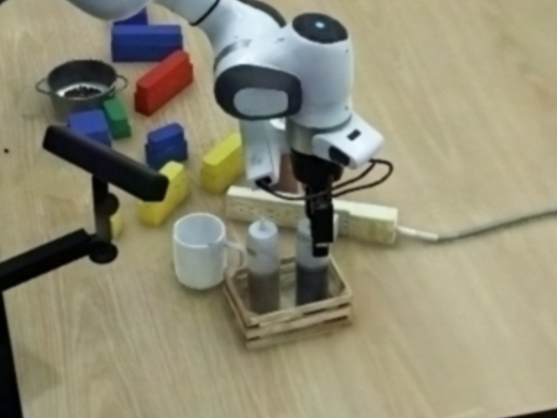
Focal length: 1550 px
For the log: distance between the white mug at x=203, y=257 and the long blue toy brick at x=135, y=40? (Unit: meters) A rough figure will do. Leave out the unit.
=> 0.6
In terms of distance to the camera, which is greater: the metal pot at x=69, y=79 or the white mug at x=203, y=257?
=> metal pot
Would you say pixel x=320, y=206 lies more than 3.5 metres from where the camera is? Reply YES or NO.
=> NO.
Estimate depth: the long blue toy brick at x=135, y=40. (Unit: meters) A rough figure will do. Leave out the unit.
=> 2.7
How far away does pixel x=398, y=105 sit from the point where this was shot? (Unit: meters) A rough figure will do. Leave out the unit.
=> 2.6
